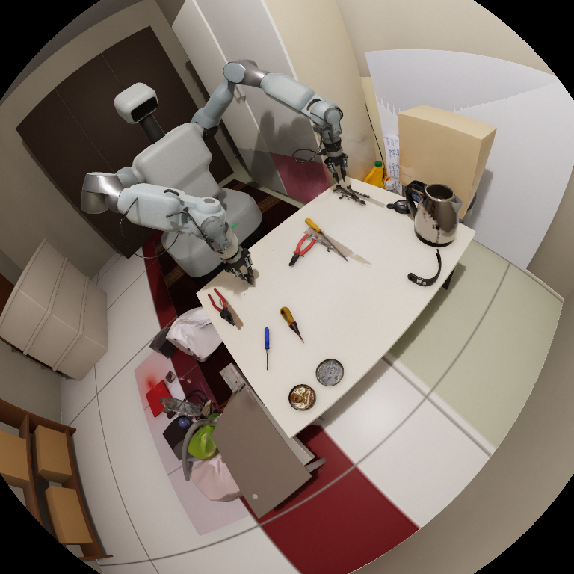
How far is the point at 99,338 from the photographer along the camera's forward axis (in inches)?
54.40

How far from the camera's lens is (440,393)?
0.661 meters

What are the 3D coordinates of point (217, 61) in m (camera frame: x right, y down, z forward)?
(-0.396, -1.278, 0.859)

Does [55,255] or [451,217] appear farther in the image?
[55,255]

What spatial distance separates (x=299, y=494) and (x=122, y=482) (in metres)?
1.063

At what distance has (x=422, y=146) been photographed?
58.4 centimetres

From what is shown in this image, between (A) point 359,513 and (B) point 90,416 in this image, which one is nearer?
(A) point 359,513

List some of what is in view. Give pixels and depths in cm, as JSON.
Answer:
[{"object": "grey tin lid", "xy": [329, 372], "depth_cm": 54.8}, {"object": "steel electric kettle", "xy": [434, 219], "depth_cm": 56.7}, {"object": "red slab", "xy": [161, 392], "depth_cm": 103.7}]

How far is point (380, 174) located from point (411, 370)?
1005 mm

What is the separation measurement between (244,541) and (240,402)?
2.224ft

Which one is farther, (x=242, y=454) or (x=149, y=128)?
(x=149, y=128)

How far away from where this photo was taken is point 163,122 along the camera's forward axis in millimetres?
1602

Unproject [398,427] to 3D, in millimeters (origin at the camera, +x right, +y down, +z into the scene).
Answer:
(388, 489, 654)

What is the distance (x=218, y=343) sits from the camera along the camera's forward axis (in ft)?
3.315

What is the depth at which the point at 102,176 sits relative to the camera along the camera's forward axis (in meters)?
0.430

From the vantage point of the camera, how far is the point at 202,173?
90.8 cm

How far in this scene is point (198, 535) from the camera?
0.557m

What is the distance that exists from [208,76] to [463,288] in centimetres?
189.2
